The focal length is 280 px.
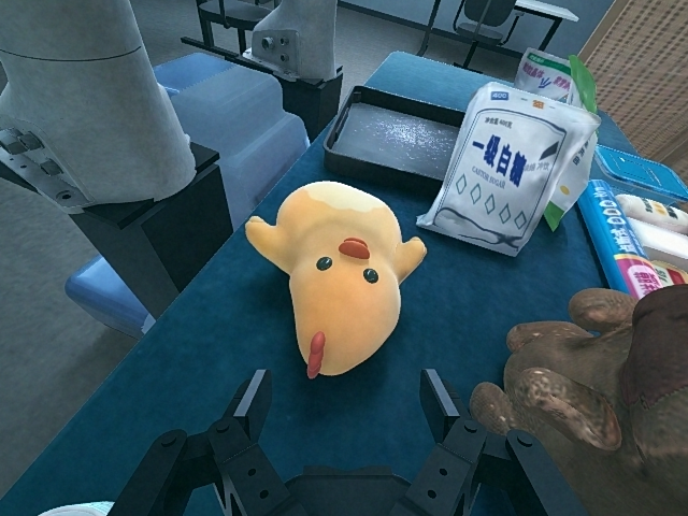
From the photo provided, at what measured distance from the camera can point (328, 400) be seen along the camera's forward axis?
231 millimetres

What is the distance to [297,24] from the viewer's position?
0.56 meters

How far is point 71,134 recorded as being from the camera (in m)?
0.26

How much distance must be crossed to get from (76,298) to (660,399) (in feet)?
3.32

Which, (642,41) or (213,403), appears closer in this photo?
(213,403)

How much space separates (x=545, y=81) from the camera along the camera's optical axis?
506 mm

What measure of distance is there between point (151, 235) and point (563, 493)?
0.40 metres

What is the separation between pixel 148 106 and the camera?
0.29m

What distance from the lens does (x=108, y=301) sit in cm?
69.8

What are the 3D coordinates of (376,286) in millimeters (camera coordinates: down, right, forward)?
(21, 24, 205)

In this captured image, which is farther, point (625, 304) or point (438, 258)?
point (438, 258)

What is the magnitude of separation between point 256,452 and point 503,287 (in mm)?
334

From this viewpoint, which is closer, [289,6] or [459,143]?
[459,143]

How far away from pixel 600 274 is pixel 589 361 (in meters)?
0.30

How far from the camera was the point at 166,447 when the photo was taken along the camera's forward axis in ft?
0.34

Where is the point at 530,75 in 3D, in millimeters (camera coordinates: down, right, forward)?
(-342, 350, 519)

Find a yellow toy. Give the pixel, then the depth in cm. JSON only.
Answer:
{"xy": [347, 309], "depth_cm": 19.6}

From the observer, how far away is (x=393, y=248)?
240 millimetres
